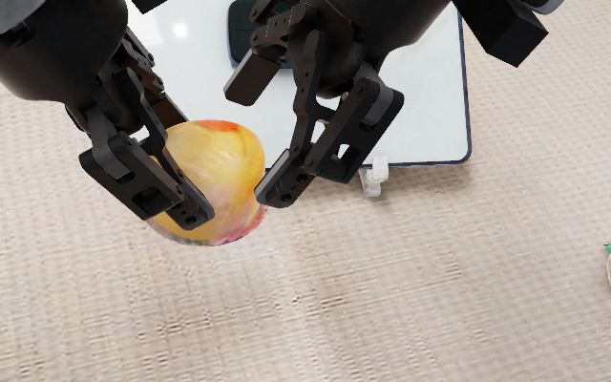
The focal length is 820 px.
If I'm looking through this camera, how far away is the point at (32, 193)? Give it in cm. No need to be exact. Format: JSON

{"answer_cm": 69}

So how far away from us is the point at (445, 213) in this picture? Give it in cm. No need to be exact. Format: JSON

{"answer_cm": 71}

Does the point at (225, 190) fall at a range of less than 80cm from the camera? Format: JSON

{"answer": true}

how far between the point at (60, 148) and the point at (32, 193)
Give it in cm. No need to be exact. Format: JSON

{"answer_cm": 6}

